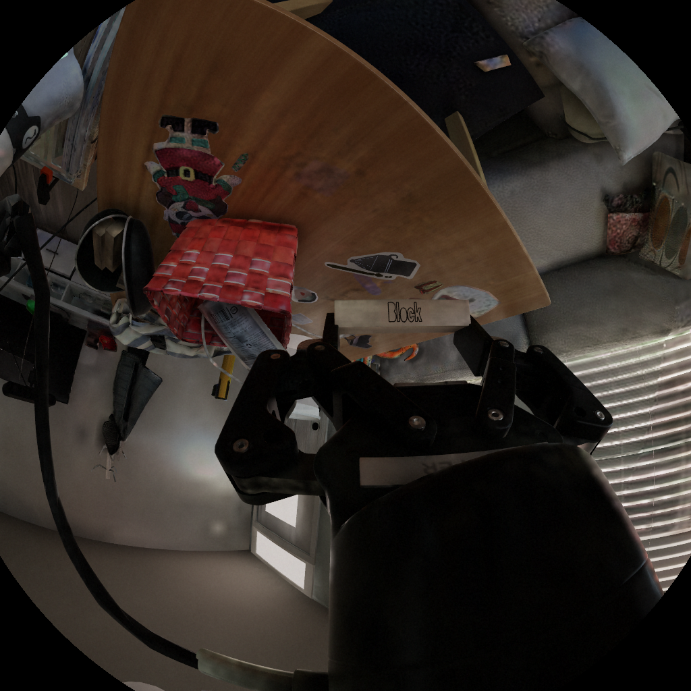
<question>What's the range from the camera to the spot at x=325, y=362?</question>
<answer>10.7 cm</answer>
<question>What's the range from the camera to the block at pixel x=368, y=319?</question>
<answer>14.3 cm</answer>
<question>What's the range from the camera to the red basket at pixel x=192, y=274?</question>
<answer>19.4 cm</answer>
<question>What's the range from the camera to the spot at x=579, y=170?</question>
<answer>47.6 cm</answer>
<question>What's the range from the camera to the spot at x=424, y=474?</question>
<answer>6.3 cm</answer>
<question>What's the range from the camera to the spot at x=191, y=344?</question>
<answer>46.3 cm</answer>
